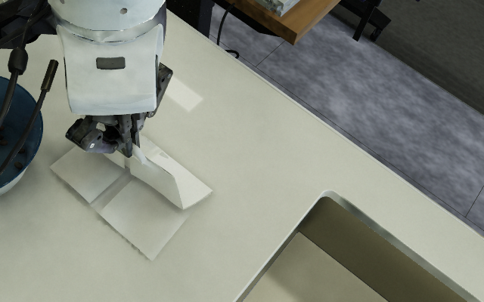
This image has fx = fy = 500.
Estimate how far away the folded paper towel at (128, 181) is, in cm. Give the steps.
Physical size ≈ 11.7 cm
Edge pixels: (100, 215), (158, 147)
Apparent size = √((158 − 100)² + (215 − 147)²) = 89 px
Distance = focal length × physical size ÷ apparent size = 500 × 11.7 ÷ 89 = 65.7 cm
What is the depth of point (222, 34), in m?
1.97
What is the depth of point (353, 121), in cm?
184.4
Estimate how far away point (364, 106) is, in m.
1.89
